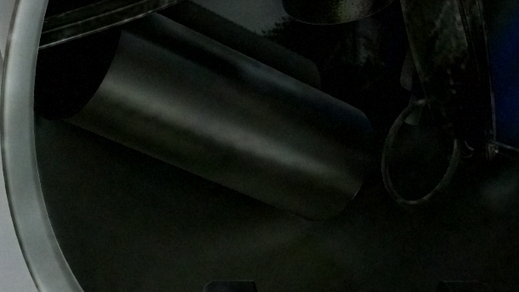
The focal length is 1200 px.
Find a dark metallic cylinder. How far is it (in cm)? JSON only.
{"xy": [190, 91], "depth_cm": 28.1}
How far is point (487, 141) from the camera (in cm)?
30.1
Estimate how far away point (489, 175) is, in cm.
31.3
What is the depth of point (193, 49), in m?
0.285
